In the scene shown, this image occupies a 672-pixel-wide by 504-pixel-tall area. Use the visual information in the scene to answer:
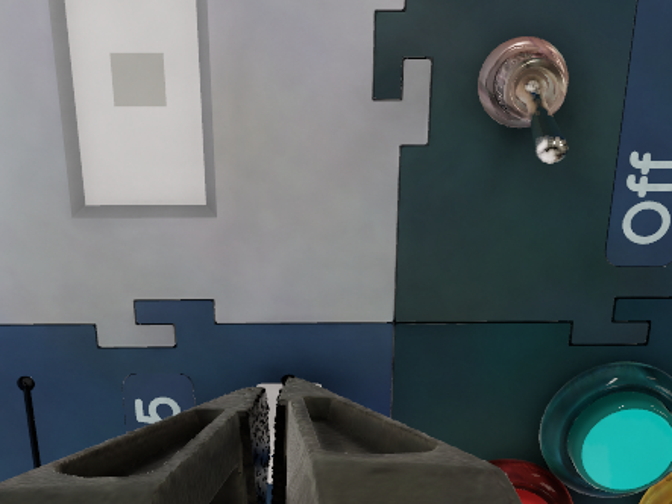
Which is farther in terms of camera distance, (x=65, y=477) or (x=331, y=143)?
(x=331, y=143)

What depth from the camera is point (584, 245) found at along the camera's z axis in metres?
0.165

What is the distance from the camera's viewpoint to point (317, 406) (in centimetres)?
12.2

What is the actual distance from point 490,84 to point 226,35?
0.050m

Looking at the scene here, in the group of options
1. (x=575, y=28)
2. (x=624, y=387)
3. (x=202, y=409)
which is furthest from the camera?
(x=624, y=387)

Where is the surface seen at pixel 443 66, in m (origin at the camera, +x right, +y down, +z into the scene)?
(0.020, -0.035, 0.152)

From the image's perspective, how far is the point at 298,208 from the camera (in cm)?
16.1

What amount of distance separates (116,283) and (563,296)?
0.092 meters

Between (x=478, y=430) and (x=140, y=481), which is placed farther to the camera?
(x=478, y=430)

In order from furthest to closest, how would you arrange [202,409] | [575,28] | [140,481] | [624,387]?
1. [624,387]
2. [575,28]
3. [202,409]
4. [140,481]

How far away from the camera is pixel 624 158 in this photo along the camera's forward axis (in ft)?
0.523

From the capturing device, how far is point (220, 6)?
148mm

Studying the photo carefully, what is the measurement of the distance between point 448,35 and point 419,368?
6.9cm

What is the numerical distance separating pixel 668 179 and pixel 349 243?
0.064 metres

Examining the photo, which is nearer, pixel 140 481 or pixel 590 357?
pixel 140 481

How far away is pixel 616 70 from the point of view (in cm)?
15.4

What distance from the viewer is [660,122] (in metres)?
0.157

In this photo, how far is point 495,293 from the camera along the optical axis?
0.168 metres

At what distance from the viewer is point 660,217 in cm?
16.4

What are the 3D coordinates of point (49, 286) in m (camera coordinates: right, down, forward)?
(-0.059, 0.007, 0.164)

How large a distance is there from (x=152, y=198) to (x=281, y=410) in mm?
62

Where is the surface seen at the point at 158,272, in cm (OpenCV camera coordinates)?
(-3.6, 0.4, 16.4)
